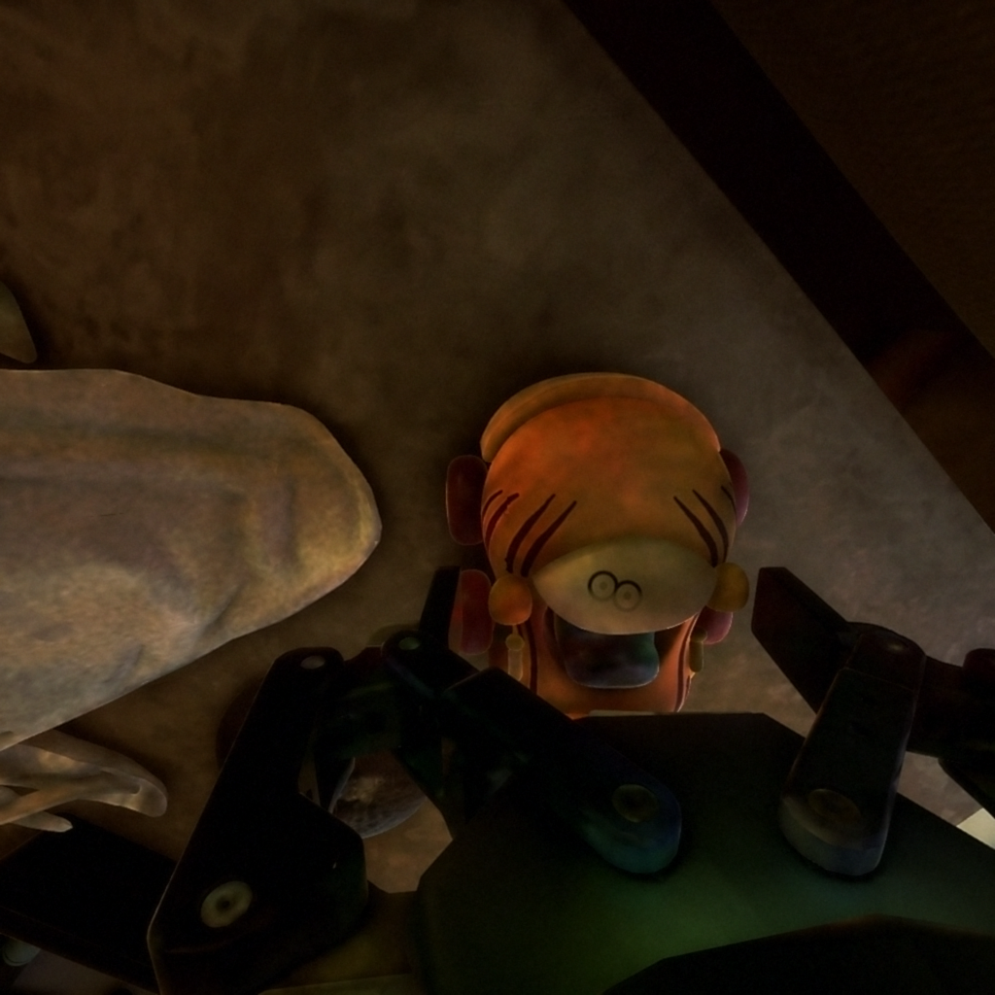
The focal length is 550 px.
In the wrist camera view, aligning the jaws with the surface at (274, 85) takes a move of 10 cm to the left and 14 cm up.
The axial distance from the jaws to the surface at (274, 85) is 3 cm.
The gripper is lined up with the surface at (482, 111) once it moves 4 cm to the left and 14 cm up.
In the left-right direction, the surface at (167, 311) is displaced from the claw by 14 cm to the left.
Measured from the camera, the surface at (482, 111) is 16 cm away.
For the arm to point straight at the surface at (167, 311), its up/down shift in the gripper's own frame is 8 cm up.
